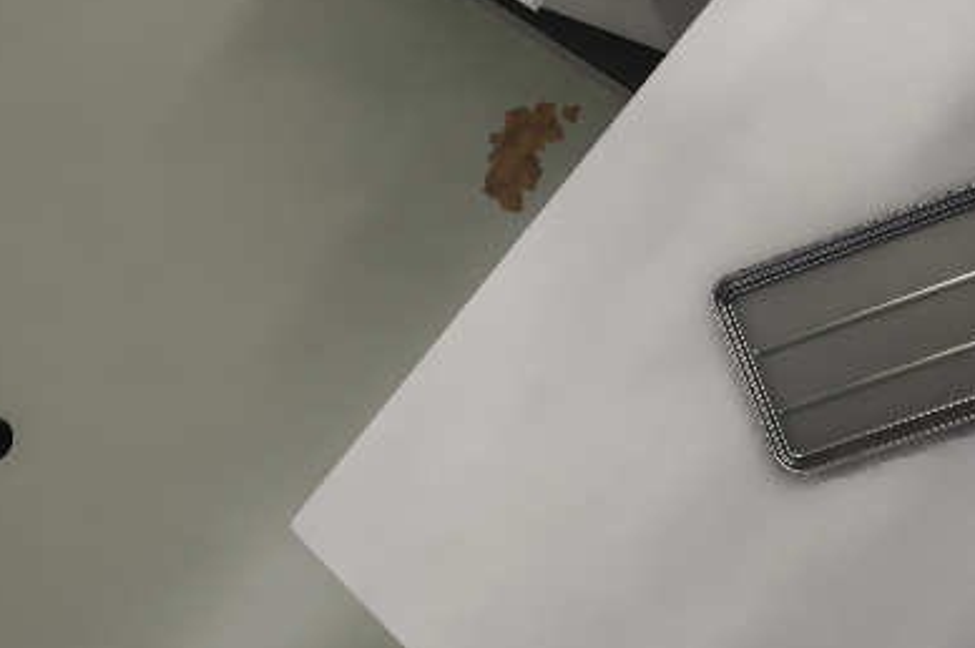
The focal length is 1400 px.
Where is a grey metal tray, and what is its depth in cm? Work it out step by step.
Position in the image: (938, 330)
Endpoints: (873, 218), (951, 426)
Size in pixels = √((951 - 873)² + (426 - 218)²) = 222 px
Real size ≈ 15.1 cm
Depth = focal length × real size / size in pixels = 1400 × 15.1 / 222 = 95.2 cm
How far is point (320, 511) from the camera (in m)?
1.11
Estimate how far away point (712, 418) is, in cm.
101.7
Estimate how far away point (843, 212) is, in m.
1.01
